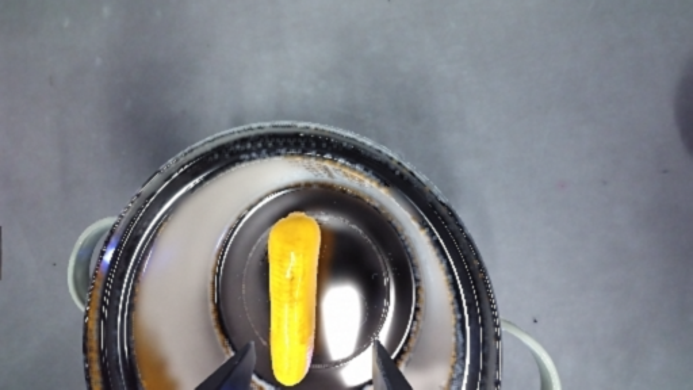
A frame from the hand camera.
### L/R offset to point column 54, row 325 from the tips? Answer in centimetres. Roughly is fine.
34 centimetres left

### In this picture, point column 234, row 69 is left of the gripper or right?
left

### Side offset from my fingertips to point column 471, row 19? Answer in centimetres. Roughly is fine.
15 centimetres right

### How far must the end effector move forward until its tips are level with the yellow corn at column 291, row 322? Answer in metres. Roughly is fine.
0.05 metres

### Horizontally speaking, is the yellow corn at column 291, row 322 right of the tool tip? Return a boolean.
false

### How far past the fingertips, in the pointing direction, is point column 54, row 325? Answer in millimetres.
164 millimetres

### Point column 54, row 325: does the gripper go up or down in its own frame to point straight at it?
down

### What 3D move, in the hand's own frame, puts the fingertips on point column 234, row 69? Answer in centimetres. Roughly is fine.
12 centimetres left, then 19 centimetres up, then 22 centimetres forward

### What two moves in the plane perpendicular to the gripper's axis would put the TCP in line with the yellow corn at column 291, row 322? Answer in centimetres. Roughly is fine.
2 centimetres left, then 3 centimetres down

